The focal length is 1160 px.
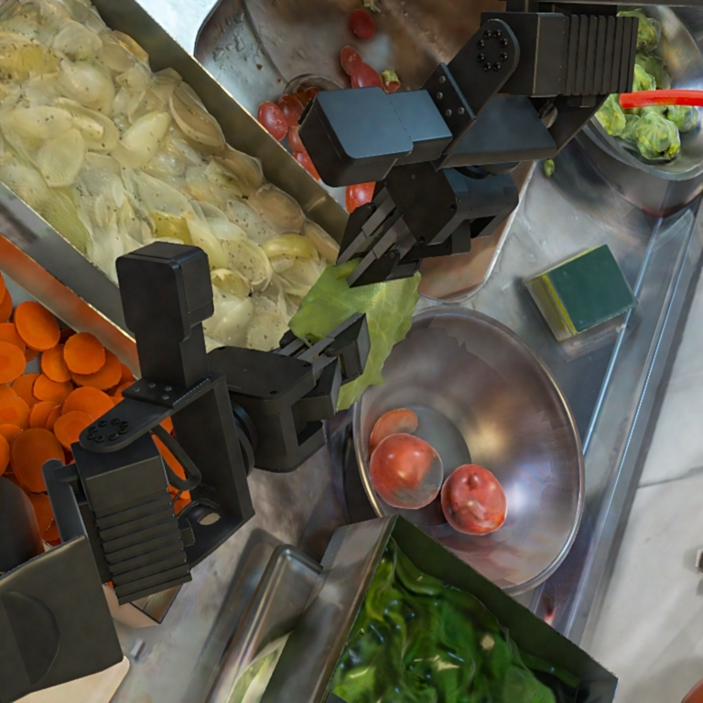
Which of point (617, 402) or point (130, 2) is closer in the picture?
point (130, 2)

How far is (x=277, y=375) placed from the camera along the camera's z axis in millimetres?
695

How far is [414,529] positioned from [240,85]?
0.61 metres

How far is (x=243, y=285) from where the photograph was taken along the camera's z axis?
981 mm

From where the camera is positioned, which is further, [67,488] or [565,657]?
[565,657]

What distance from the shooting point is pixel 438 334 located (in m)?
1.05

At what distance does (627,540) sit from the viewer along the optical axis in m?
1.10

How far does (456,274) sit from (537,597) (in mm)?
344

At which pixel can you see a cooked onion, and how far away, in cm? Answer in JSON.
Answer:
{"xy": [28, 134], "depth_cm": 88.3}

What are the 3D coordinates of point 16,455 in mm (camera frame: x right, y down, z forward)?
(-232, 72, 806)

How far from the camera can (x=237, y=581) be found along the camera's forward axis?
0.92m

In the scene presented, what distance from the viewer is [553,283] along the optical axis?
3.915 feet

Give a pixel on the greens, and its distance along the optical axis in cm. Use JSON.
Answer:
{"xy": [464, 675], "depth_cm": 88.3}

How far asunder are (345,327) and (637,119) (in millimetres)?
706

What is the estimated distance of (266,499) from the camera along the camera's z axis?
0.96 metres

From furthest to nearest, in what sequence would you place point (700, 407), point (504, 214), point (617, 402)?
point (617, 402)
point (700, 407)
point (504, 214)

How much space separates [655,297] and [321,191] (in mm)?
462

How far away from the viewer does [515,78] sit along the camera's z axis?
2.025 ft

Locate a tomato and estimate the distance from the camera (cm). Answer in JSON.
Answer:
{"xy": [483, 508], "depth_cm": 102.8}

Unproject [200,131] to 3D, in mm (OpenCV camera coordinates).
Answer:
(-128, -186, 982)
